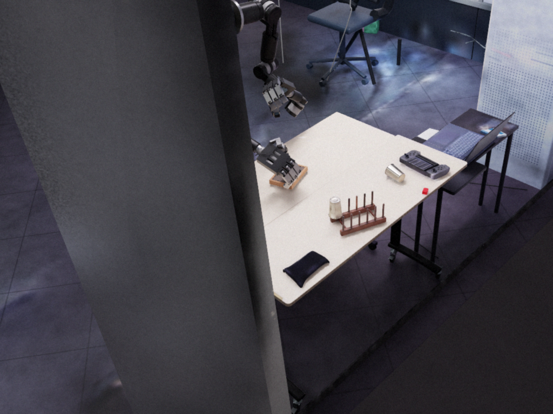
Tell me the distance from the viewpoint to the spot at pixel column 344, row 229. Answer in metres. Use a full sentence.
The range from the camera to the spot at pixel column 344, row 229 is 2.72 m.
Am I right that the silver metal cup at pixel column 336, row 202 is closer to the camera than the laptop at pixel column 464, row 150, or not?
Yep
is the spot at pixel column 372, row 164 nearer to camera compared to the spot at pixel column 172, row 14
Nope
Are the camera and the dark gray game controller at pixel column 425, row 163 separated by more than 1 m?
Yep
